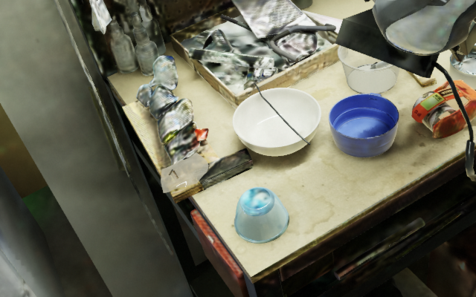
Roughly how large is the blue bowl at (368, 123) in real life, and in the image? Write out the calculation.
True span ≈ 10.2 cm
Opposite edges: (329, 125), (397, 125)
Apparent span = 397 - 329 = 68 px
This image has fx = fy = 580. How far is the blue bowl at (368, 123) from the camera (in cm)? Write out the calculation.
Depth = focal length · true span / apparent span = 580 · 10.2 / 68 = 87.0 cm
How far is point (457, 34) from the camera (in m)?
0.566
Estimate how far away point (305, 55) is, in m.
1.067
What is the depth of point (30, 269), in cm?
160.3
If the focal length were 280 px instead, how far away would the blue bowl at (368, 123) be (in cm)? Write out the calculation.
Depth = focal length · true span / apparent span = 280 · 10.2 / 68 = 42.0 cm
